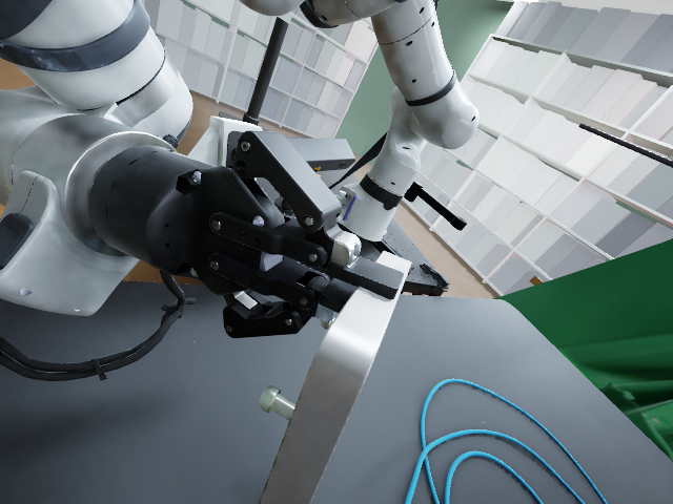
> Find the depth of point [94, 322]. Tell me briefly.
About 36.7 centimeters.
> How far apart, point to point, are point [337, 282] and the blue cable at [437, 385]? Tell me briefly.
48.4 centimeters
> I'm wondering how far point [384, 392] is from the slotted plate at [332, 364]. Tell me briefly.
About 44.0 centimeters, straight-line.
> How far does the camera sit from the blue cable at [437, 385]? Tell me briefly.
Looks like 55.3 centimeters.
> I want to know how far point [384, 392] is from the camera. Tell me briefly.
Estimated at 49.5 centimeters.
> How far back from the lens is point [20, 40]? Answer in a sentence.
I'd say 18.0 centimeters.
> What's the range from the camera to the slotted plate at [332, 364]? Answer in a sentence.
It's about 10.9 centimeters away.
